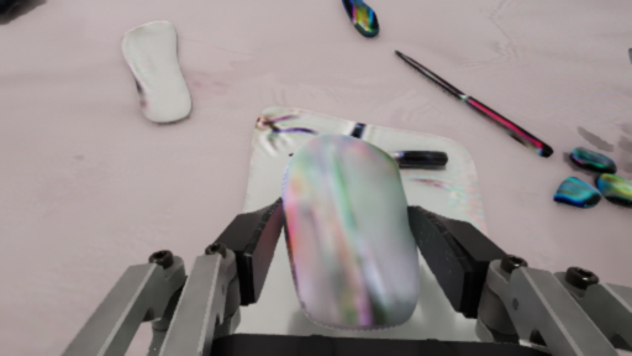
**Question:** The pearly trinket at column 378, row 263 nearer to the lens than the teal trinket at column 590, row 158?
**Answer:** yes

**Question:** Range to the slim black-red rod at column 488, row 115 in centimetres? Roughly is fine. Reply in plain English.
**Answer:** Around 27 centimetres.

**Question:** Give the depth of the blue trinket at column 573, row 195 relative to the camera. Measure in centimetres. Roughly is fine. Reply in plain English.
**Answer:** It's about 22 centimetres away.

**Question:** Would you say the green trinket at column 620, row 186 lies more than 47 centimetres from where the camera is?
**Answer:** no

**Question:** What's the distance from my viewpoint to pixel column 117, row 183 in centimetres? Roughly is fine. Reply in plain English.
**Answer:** About 20 centimetres from the camera.

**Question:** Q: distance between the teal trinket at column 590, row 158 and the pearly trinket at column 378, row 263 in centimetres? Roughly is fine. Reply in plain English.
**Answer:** They're about 27 centimetres apart.

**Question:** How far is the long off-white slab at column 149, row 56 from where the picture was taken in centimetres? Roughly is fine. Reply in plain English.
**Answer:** Looks like 28 centimetres.

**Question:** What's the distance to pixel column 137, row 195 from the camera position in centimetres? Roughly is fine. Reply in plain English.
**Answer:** Approximately 20 centimetres.

